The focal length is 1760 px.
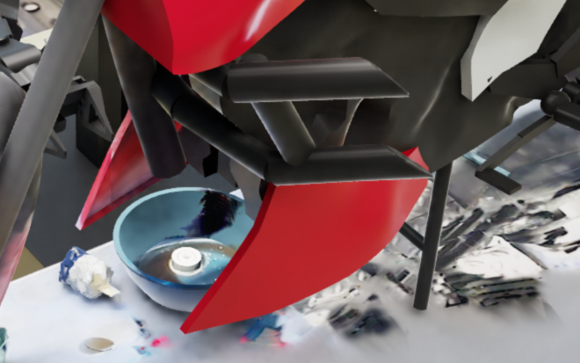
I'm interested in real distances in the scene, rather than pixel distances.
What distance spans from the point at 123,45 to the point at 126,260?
444 millimetres

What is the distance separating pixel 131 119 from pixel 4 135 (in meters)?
0.371

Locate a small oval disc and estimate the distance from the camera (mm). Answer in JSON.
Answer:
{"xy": [93, 344], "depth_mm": 2368}

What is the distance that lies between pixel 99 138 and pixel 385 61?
1285 mm

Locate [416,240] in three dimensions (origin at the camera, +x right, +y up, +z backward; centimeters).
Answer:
(17.4, -8.1, -242.8)

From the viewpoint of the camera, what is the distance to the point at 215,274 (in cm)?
248.7

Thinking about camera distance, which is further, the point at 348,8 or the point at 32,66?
the point at 32,66

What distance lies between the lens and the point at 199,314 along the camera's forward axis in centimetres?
208.8

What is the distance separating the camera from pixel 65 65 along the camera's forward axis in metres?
1.816

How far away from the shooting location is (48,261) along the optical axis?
10.180ft

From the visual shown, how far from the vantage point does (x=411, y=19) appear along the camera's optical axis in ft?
6.823

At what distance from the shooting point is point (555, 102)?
7.381 ft

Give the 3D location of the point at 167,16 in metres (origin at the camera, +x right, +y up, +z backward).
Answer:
(-0.120, 0.162, -1.724)

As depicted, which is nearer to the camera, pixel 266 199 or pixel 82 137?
pixel 266 199

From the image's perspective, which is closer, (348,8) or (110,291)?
(348,8)

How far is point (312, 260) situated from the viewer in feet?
6.984

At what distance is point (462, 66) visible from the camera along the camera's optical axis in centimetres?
219.7

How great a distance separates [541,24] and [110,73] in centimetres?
119.4
